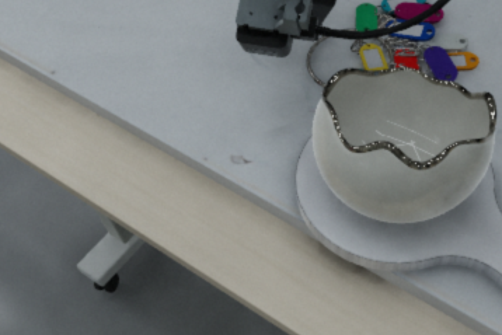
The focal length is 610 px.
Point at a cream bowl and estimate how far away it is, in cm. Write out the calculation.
Pixel: (376, 143)
Endpoints: (313, 145), (493, 145)
Size in the image = 493 - 313 = 180 px
Physical size: about 12.4 cm
Depth = focal length * physical size / size in the image = 610 * 12.4 / 180 = 42.0 cm
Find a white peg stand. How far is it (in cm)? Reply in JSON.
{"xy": [473, 241], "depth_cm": 48.1}
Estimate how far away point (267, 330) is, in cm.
115.2
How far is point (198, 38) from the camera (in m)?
0.632
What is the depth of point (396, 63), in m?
0.591
